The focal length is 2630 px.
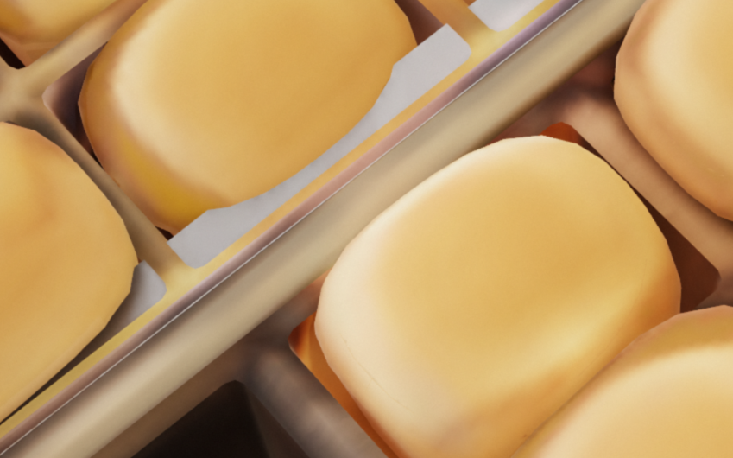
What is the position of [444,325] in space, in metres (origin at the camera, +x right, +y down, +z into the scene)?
(0.012, 0.015, 0.414)

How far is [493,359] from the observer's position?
0.41 metres

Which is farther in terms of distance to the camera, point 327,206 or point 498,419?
point 327,206

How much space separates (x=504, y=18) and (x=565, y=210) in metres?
0.05

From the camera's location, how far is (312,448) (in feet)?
1.39

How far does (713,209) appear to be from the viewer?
428 mm

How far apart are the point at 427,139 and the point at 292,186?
25mm

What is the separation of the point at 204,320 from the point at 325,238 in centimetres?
2.4

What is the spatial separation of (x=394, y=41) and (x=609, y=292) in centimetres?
6.6

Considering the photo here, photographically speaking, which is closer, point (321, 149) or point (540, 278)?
point (540, 278)

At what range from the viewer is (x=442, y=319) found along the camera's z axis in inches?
16.32

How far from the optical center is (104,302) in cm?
43.3

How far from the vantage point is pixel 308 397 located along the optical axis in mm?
426

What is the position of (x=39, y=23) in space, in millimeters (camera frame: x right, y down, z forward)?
(-58, -36, 466)

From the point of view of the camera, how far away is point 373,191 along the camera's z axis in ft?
1.43

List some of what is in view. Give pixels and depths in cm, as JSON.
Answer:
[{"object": "golden loaf", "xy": [429, 366], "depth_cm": 41.3}]

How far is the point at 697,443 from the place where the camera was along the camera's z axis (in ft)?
1.31
